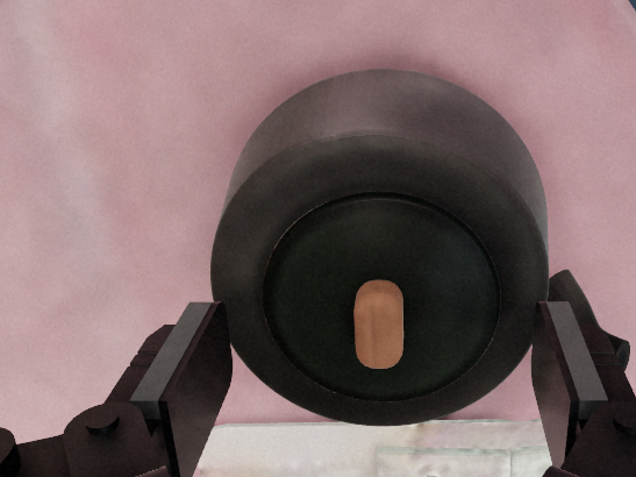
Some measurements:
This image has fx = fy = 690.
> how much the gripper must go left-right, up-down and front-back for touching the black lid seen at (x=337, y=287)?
1.1 centimetres to the left, 0.6 centimetres up, 1.1 centimetres forward.
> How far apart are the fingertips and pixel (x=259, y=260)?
Approximately 3.7 centimetres.
